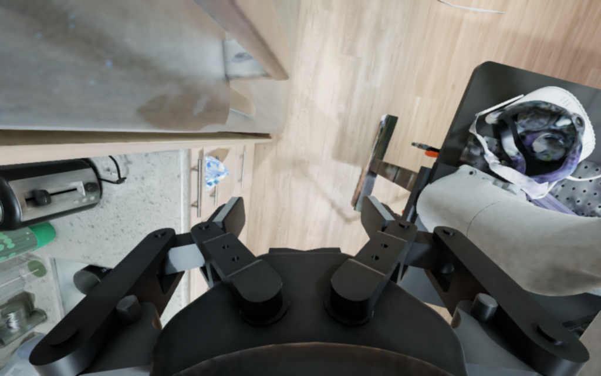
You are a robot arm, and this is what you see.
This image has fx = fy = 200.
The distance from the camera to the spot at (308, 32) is 122.0 centimetres.
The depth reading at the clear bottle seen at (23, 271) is 65.5 centimetres.
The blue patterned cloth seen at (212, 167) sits 77.4 centimetres from the camera.
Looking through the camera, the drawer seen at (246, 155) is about 118.5 centimetres away.
